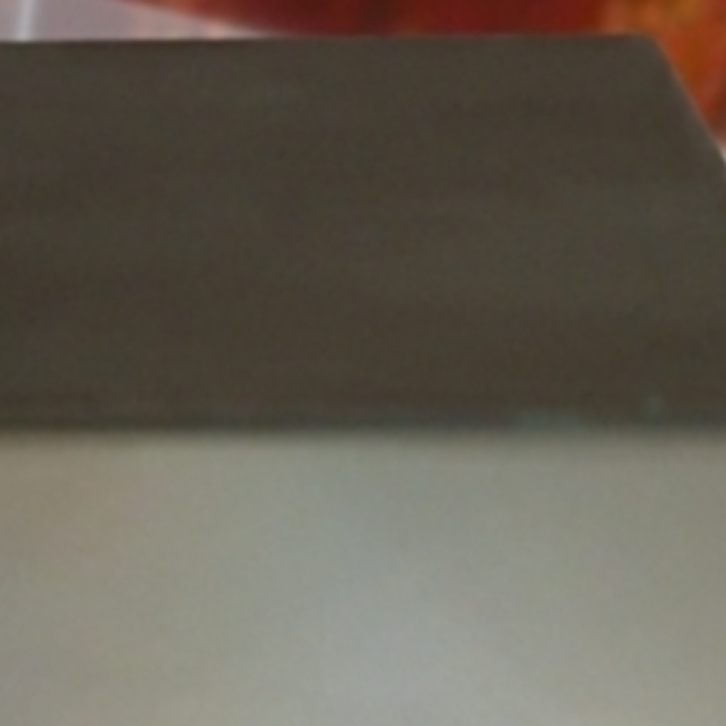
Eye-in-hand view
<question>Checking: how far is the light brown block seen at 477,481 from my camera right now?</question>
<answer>81 mm</answer>
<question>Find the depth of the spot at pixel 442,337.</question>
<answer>86 mm</answer>
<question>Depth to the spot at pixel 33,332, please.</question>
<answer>86 mm</answer>
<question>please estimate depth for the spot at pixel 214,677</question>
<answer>85 mm</answer>
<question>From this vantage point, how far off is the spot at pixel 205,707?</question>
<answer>86 mm</answer>
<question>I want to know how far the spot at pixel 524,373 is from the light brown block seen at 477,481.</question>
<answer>5 mm</answer>
